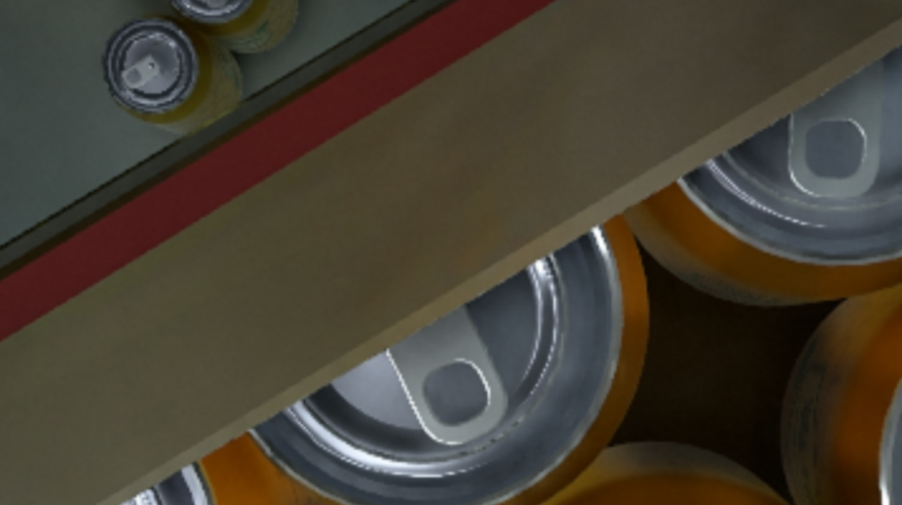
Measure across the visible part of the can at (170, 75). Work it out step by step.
Real size ≈ 6.2 cm
Edge pixels: (142, 121), (197, 33)
Size in pixels = √((197 − 142)² + (121 − 33)²) = 104 px
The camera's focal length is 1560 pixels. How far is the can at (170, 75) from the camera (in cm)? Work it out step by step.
Depth = focal length × real size ÷ size in pixels = 1560 × 6.2 ÷ 104 = 93.0 cm
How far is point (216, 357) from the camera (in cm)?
20.3
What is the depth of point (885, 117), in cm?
22.1
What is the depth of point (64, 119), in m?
1.015
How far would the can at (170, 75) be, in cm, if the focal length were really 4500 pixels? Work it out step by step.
Depth = focal length × real size ÷ size in pixels = 4500 × 6.2 ÷ 104 = 268.3 cm
